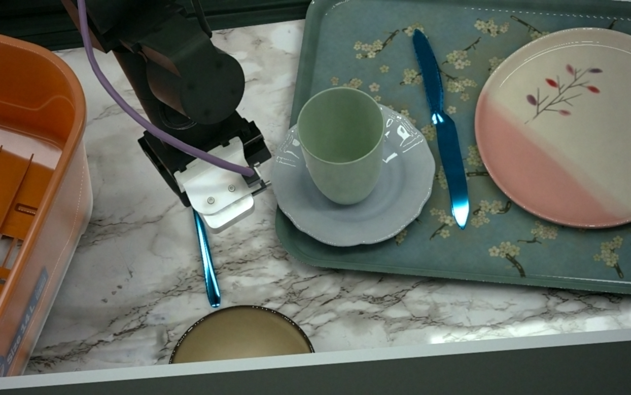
Please tell me the depth of the blue fork @ (211, 284) as seen from the camera. Measure in feet. A rough figure will do.
6
Tell me how far it is between the point at (46, 14) and the blue fork @ (211, 284). Measure in feet. A rough figure will do.
1
Any idea how far the point at (540, 215) is from the point at (57, 378), in feet? A rough figure will do.
3
Can you tell how far the blue utensil @ (456, 181) is from the camera, in feet? A rough figure will do.
6
I need to know if the light green cup @ (325, 136) is closer than 3.7 feet to the camera. Answer yes or no.
No.
Please verify whether the lens is less than 9 feet from the point at (21, 1). Answer yes or no.
Yes.
